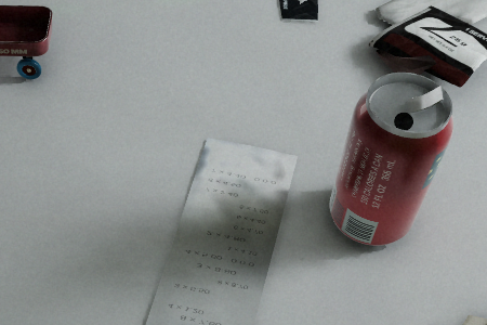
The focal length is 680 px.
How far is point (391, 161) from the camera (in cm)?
43.8
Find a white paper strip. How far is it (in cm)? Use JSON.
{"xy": [220, 312], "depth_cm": 48.2}
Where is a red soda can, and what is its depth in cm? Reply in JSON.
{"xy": [400, 158], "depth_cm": 43.3}
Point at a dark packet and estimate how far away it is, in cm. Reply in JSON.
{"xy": [455, 44], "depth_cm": 61.6}
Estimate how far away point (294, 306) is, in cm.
48.9
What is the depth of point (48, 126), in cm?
57.9
